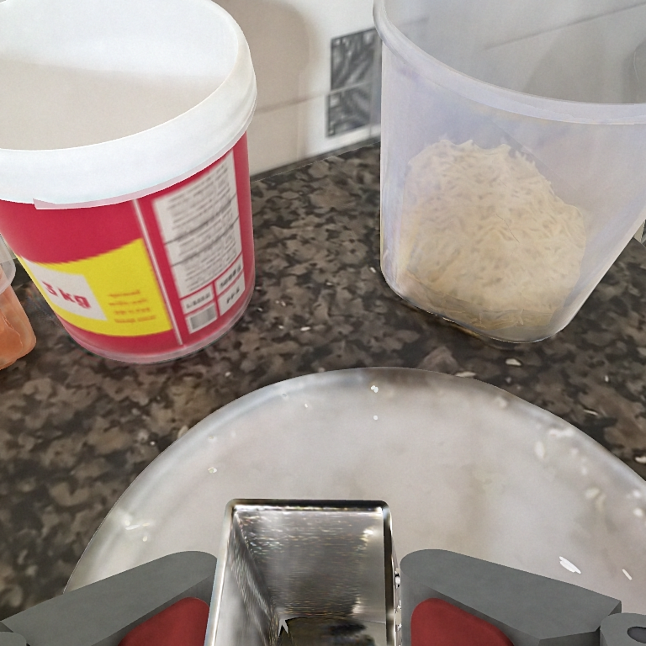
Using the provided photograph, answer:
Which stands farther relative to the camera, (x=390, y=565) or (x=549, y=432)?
(x=549, y=432)

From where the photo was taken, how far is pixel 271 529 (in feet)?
0.559

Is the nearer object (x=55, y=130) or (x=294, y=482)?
(x=294, y=482)

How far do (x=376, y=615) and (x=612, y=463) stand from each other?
0.171 m

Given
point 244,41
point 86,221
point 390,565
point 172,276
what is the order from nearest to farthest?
point 390,565 < point 86,221 < point 244,41 < point 172,276

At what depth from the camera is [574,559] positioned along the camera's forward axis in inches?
13.17

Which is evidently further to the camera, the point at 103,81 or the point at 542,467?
the point at 103,81

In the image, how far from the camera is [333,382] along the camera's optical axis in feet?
1.294

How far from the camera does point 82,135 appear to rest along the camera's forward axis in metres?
0.439

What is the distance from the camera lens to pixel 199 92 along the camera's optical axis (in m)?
0.417

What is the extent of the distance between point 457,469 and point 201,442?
0.522ft

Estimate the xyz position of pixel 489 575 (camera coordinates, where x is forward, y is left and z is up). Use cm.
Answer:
(14.9, -4.2, -6.3)

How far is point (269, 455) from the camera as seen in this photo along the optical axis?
14.78 inches

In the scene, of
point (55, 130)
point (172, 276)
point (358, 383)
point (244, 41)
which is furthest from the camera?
point (55, 130)

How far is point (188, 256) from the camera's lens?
357 millimetres

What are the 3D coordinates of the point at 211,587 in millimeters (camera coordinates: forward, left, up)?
(155, 29, -69)

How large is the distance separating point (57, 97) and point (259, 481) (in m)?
0.295

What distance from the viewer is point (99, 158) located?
0.907 feet

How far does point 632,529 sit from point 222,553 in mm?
288

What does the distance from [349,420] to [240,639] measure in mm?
222

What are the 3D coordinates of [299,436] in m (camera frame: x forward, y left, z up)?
(0.383, 0.015, -0.073)

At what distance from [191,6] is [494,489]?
0.353 m

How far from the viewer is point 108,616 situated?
0.137 metres
